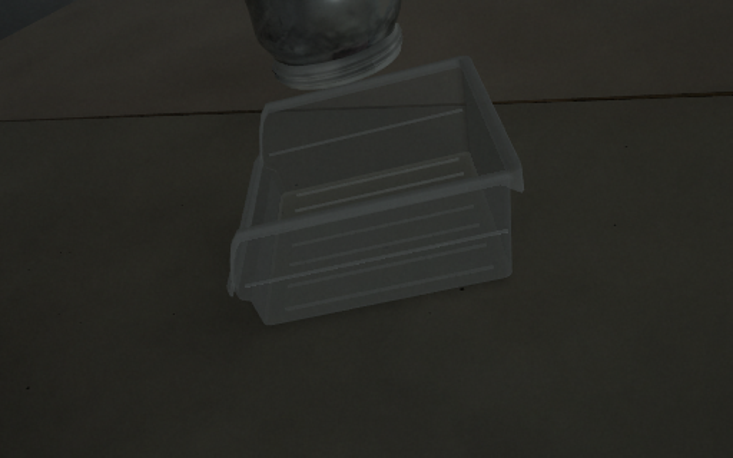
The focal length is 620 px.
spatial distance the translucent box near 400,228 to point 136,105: 314 millimetres.
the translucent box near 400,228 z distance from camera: 195 millimetres.
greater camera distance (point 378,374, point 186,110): Point 186,110.
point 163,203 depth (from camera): 315 millimetres.
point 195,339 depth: 226 millimetres.
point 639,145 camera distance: 257 millimetres.
